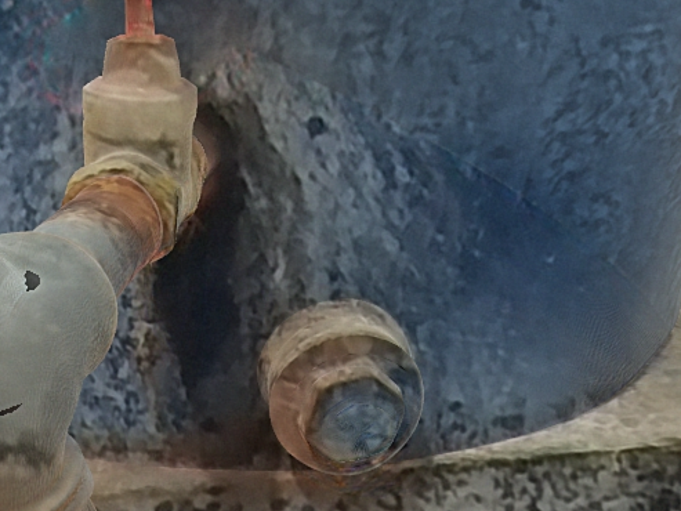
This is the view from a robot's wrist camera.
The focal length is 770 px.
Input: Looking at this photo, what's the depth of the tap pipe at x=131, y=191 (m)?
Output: 0.203 m.
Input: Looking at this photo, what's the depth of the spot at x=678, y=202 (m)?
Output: 0.418 m.
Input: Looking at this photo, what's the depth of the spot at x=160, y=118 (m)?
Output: 0.220 m.
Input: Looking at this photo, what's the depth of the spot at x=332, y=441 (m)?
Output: 0.296 m.
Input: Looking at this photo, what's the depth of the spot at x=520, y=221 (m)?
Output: 0.333 m.
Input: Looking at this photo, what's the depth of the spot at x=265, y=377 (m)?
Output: 0.319 m.
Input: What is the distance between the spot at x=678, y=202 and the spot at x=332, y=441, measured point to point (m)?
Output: 0.239 m.
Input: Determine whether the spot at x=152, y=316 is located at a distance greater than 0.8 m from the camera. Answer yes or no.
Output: No.
